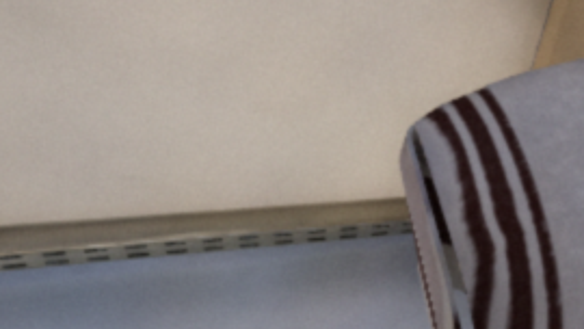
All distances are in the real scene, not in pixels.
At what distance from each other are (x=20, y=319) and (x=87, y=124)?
0.186 meters

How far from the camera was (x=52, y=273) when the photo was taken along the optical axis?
56.5 cm

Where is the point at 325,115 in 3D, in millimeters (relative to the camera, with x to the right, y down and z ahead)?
(35, -43, 485)

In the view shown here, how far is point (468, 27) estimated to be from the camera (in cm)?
43.7

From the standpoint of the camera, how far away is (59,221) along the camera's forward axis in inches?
21.10

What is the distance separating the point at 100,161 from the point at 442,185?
41.1 cm

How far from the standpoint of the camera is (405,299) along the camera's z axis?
516 millimetres

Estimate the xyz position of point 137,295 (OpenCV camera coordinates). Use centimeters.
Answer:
(-13.3, 12.2, 53.9)

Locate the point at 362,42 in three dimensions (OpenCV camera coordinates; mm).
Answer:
(62, -100, 442)

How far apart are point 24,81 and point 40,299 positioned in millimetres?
204

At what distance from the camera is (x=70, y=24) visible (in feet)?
1.399

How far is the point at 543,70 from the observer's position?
149 mm

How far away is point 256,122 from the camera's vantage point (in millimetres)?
485

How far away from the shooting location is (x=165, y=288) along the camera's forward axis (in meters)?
0.543

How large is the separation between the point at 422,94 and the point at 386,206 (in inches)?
5.06

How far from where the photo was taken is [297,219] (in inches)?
20.91
